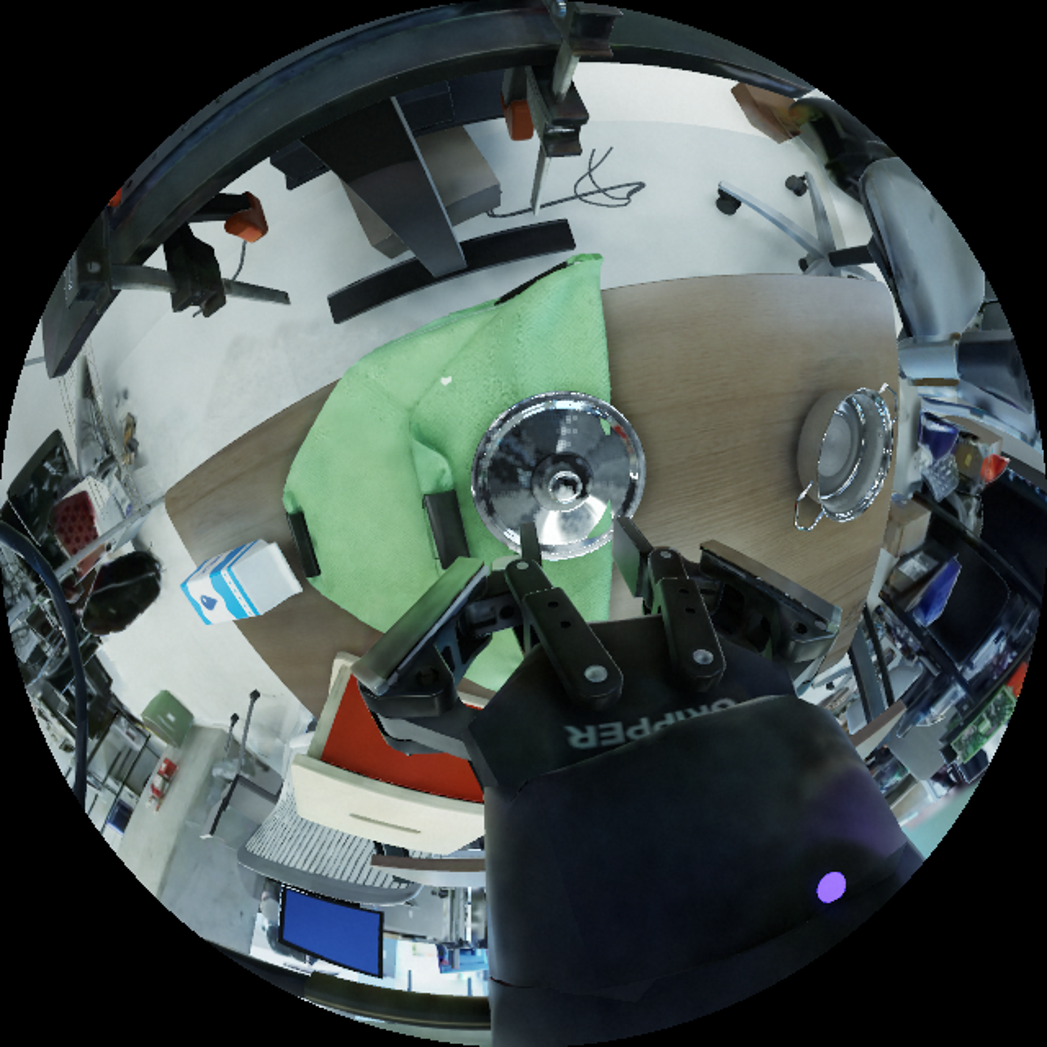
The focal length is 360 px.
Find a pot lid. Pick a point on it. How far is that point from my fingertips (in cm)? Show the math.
Where the fingertips would meet: at (574, 537), depth ≈ 17.1 cm
Pot lid: at (565, 473), depth ≈ 18.3 cm
Forward = object depth − fingertip depth = 18.3 − 17.1 = 1.2 cm
Right of the fingertips ≈ -0.3 cm
Down from the fingertips ≈ -3.2 cm
Distance = √(forward² + right² + down²) = √(1.2² + (-0.3)² + (-3.2)²) = 3.4 cm
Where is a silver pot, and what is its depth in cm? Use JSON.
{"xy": [853, 426], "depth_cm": 19.2}
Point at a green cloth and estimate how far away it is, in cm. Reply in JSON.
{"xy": [452, 381], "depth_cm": 17.4}
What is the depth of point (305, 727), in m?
0.736
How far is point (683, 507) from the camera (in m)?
0.216
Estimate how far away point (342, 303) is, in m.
0.659
